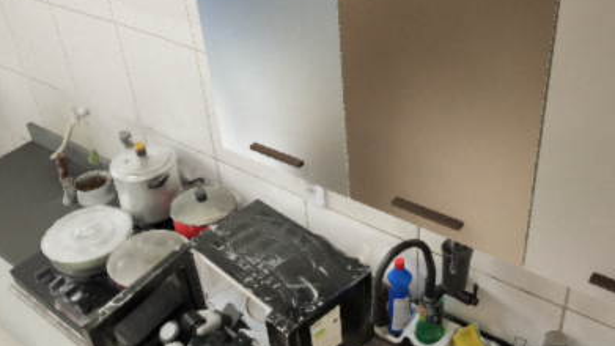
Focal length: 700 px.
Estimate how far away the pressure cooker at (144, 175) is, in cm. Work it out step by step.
Actual span ≈ 28.0 cm
Edges: (138, 143), (154, 223)
Span in the image = √((154 − 138)² + (223 − 143)²) = 82 px
Distance = focal length × actual span / span in the image = 700 × 28.0 / 82 = 239.0 cm
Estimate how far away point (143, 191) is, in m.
2.322
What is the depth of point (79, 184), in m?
2.847
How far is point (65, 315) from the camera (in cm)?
221.9
